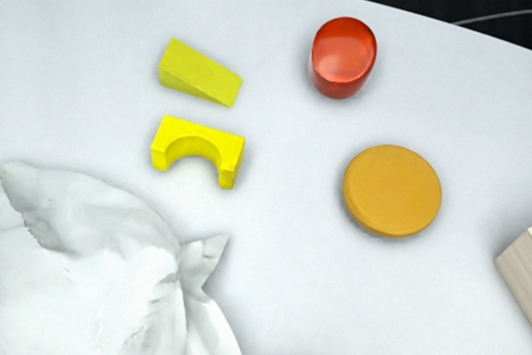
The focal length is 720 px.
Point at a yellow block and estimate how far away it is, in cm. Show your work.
Position in the image: (175, 69)
Opposite edges: (161, 58), (237, 93)
Size in pixels = √((237 - 161)² + (93 - 58)²) = 84 px
Actual size ≈ 6.4 cm
Depth = focal length × actual size / size in pixels = 720 × 6.4 / 84 = 54.9 cm
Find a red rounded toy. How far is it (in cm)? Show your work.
Position in the image: (341, 78)
Opposite edges: (334, 99), (351, 17)
Size in pixels = √((351 - 334)² + (99 - 17)²) = 84 px
Actual size ≈ 6.3 cm
Depth = focal length × actual size / size in pixels = 720 × 6.3 / 84 = 54.0 cm
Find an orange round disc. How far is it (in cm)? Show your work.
Position in the image: (385, 192)
Opposite edges: (346, 168), (437, 214)
Size in pixels = √((437 - 346)² + (214 - 168)²) = 102 px
Actual size ≈ 7.2 cm
Depth = focal length × actual size / size in pixels = 720 × 7.2 / 102 = 50.8 cm
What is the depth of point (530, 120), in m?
0.583
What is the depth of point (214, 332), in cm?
43.3
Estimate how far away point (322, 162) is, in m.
0.546
